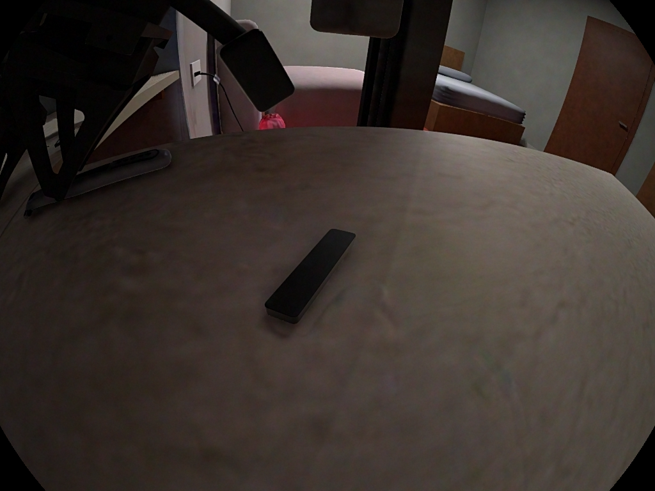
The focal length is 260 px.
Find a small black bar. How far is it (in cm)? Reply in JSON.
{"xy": [296, 305], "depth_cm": 7.0}
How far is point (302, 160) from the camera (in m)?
0.137
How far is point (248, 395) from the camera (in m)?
0.055
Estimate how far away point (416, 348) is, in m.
0.068
